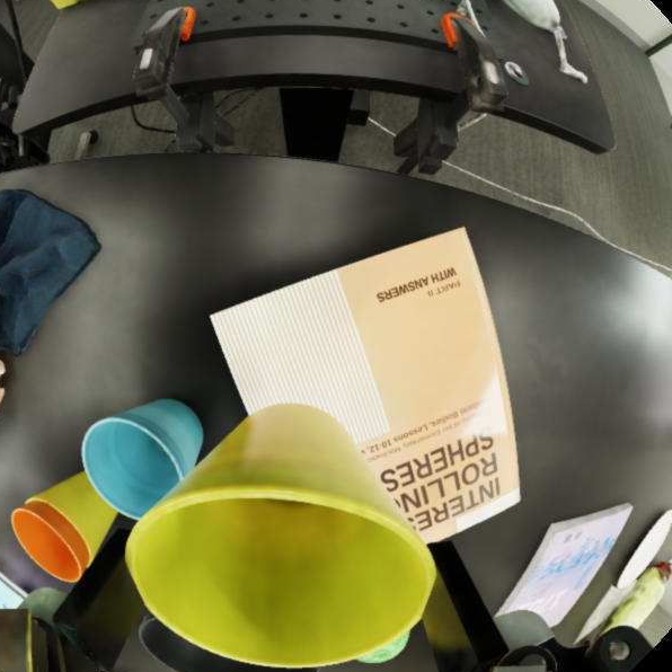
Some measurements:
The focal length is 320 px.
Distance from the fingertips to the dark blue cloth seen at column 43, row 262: 30.1 centimeters.
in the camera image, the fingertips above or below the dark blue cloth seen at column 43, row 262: Below.
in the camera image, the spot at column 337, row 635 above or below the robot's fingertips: Below.
